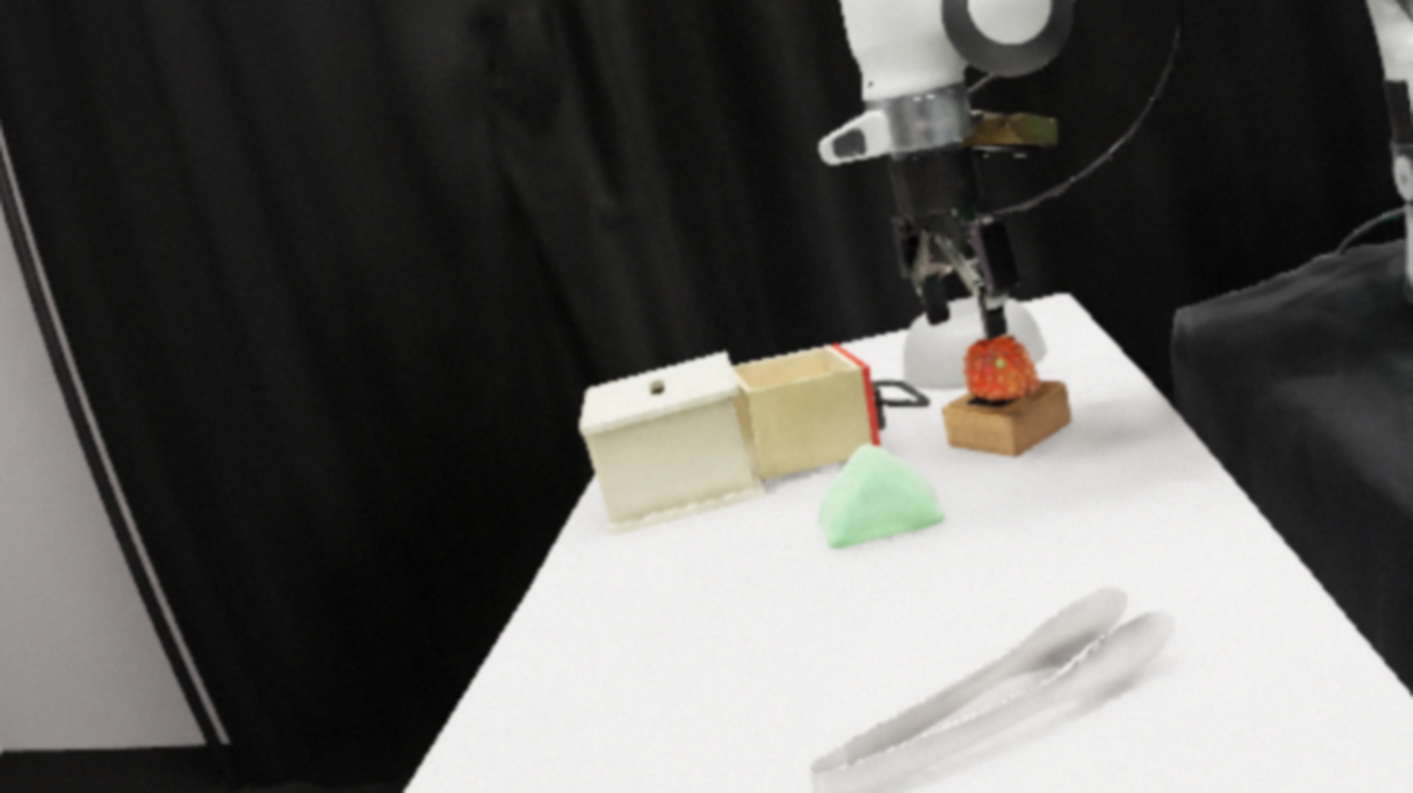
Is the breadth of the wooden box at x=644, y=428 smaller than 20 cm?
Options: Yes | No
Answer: Yes
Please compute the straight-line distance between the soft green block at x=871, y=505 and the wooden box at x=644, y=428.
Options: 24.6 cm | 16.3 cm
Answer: 24.6 cm
